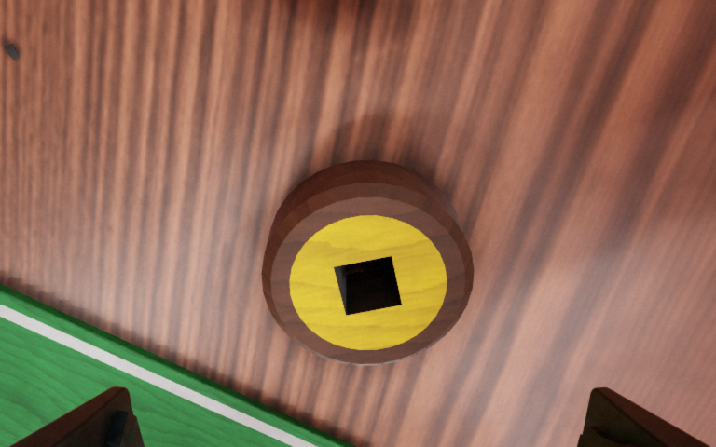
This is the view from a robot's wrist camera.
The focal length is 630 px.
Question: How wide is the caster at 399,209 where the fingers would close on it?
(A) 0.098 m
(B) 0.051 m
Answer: B

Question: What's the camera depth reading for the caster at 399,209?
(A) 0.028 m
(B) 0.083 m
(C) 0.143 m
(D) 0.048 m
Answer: C

